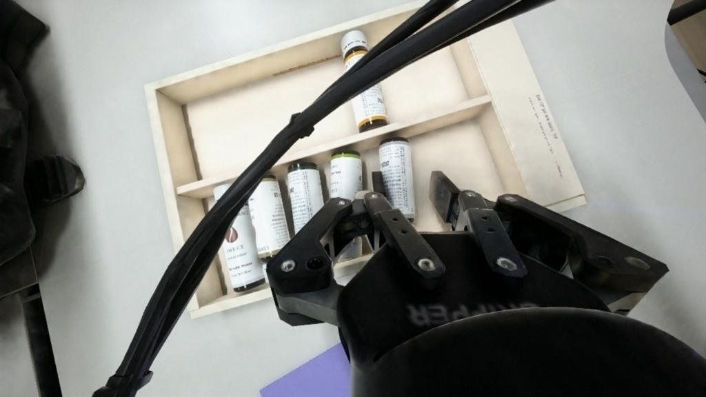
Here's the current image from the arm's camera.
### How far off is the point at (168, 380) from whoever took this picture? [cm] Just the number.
17

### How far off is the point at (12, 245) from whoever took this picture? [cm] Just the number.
17

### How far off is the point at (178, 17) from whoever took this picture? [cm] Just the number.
21

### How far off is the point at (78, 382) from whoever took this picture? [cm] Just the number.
18

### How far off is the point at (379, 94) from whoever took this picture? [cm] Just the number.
17

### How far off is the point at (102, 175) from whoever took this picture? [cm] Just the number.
19

